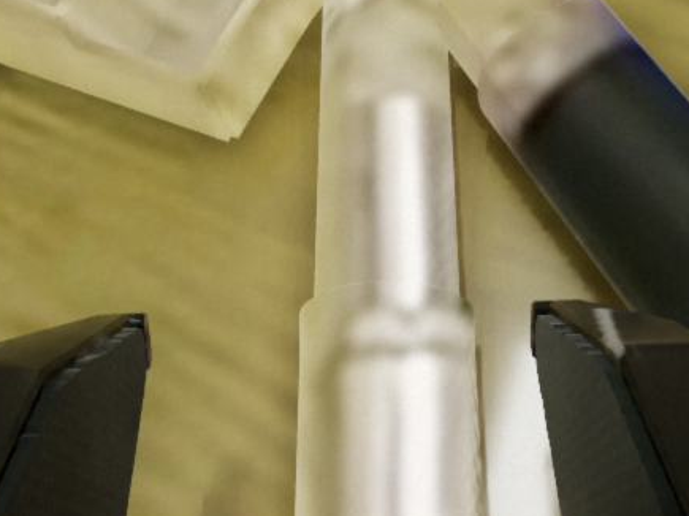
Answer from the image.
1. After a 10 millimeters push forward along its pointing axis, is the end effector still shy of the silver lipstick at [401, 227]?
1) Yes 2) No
1) Yes
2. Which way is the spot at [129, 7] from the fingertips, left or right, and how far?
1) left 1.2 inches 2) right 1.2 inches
1) left 1.2 inches
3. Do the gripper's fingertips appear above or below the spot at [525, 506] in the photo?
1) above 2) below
1) above
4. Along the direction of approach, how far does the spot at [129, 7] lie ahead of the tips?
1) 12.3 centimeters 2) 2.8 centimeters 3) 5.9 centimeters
3) 5.9 centimeters
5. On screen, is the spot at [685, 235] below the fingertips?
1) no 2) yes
1) no
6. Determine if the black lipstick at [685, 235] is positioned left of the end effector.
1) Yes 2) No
2) No
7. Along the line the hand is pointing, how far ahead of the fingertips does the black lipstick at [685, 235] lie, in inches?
0.6 inches
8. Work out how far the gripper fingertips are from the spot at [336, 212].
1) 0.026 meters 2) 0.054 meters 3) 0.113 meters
1) 0.026 meters
